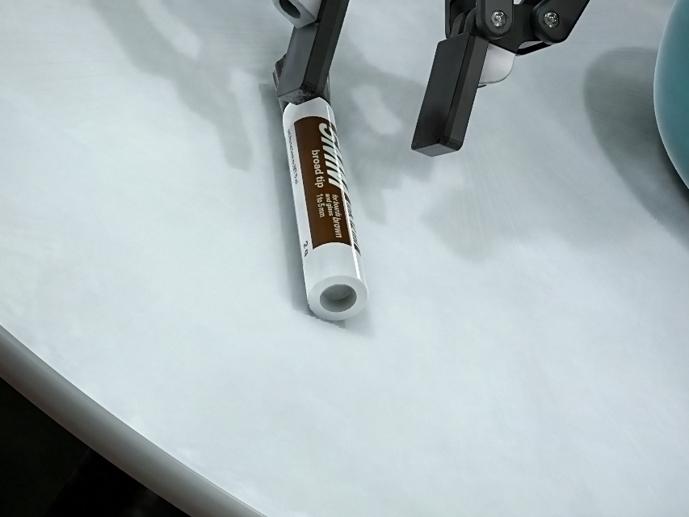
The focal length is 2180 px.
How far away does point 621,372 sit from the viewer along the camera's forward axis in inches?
28.20

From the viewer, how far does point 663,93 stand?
82.7 centimetres

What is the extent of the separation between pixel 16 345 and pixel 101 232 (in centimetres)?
6.5

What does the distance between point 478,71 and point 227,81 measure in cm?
8.7

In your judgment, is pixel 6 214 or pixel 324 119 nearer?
pixel 6 214

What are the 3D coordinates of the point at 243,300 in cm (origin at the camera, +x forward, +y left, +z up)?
(63.5, 2.9, -1.2)

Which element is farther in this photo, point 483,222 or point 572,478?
point 483,222

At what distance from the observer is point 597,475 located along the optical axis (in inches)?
26.14

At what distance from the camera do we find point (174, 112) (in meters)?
0.69

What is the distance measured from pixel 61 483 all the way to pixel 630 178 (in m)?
0.87

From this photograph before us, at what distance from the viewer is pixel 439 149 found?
692 millimetres

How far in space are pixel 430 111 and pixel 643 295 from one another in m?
0.12

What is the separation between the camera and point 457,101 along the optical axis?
0.69 metres

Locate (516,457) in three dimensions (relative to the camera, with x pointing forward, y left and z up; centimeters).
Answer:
(64.9, -5.1, -5.9)

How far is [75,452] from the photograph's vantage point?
164.5 centimetres

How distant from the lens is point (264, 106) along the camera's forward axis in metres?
0.72

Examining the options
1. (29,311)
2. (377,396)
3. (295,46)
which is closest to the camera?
(29,311)

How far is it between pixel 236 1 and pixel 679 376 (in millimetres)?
202

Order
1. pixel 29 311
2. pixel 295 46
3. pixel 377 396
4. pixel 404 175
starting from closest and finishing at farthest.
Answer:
pixel 29 311
pixel 377 396
pixel 295 46
pixel 404 175

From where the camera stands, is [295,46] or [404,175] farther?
[404,175]

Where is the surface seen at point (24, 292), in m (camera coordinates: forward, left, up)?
(0.585, 0.086, -0.009)

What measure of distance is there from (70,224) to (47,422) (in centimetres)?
105.4

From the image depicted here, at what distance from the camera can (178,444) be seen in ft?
1.88
